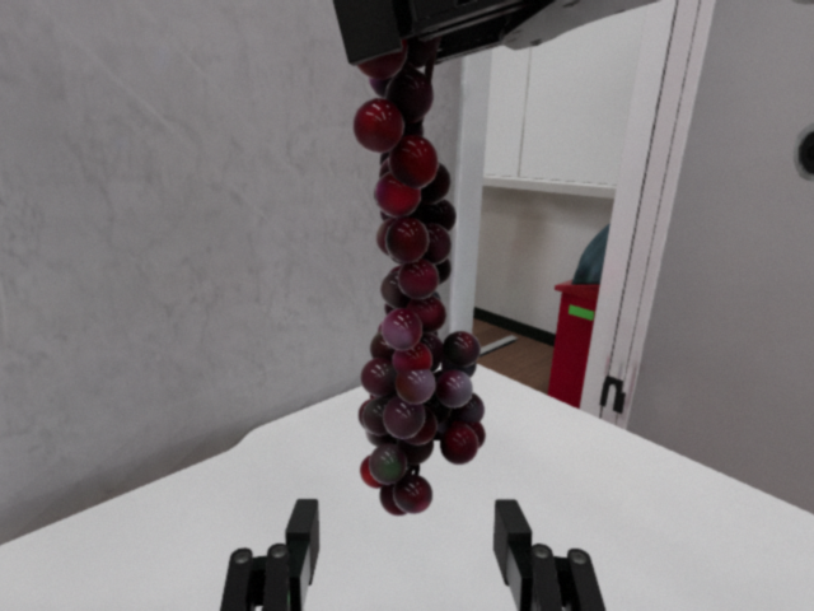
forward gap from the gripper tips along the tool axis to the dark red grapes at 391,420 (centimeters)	5.2
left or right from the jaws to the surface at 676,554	right
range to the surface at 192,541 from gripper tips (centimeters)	40.8
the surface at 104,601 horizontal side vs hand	left
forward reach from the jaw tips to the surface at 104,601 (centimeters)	21.7
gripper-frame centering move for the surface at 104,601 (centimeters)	left: 25.5 and down: 22.5
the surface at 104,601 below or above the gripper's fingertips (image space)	below
